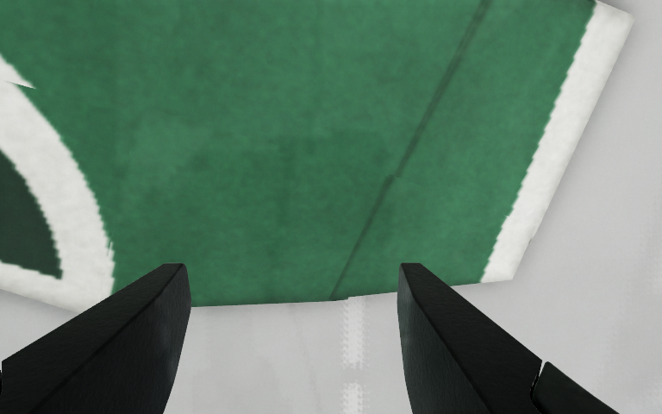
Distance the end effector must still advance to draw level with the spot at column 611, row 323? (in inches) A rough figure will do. 4 in
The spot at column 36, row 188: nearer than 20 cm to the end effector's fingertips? yep
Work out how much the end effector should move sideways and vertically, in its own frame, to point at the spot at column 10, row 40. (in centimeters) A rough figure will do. 7 cm to the left; 4 cm up
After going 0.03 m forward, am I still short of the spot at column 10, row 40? yep
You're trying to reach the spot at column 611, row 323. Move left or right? right
